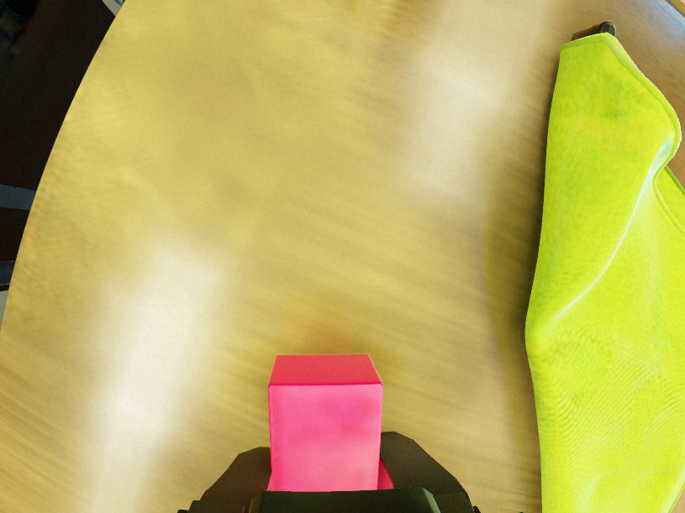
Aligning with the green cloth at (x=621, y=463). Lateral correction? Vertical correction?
Right by 141 millimeters, then down by 29 millimeters
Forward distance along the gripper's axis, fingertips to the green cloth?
18 millimeters
